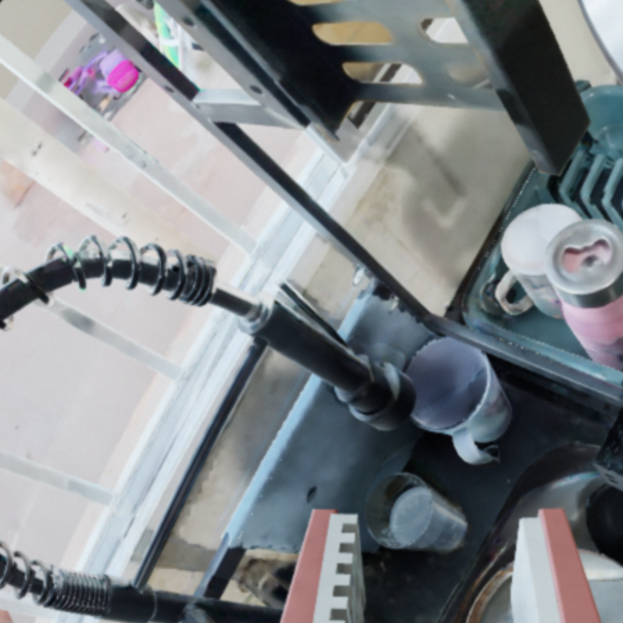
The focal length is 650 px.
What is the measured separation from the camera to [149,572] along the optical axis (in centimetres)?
38.9

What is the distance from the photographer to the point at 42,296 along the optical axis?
0.293m

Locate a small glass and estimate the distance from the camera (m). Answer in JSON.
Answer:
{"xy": [441, 525], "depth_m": 0.533}

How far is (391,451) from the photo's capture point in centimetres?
61.6

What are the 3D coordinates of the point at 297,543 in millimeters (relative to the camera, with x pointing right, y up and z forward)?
(-16, -199, 540)

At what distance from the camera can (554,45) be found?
0.205 metres

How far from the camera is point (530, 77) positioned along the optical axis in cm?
20.2

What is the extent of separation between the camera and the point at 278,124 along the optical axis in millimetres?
331

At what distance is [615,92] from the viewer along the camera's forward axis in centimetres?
63.9

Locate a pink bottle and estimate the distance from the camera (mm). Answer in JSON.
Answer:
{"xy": [580, 275], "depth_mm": 473}

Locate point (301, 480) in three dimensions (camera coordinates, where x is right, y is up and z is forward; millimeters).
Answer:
(-10, -138, 523)

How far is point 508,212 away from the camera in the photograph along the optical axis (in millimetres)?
653
